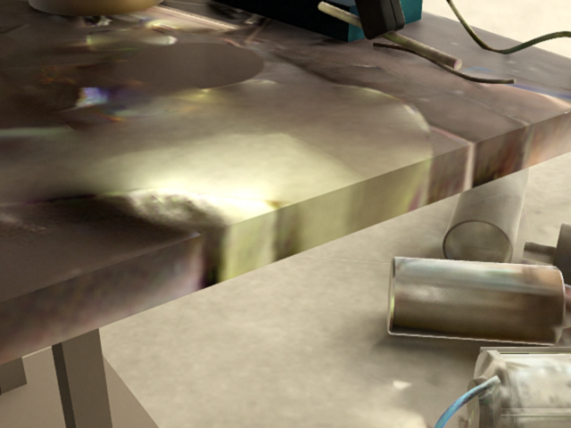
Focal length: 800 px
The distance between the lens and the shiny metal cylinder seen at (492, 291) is 128 centimetres.
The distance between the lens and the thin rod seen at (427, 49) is 41 centimetres.
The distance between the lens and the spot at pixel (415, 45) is 41 centimetres.
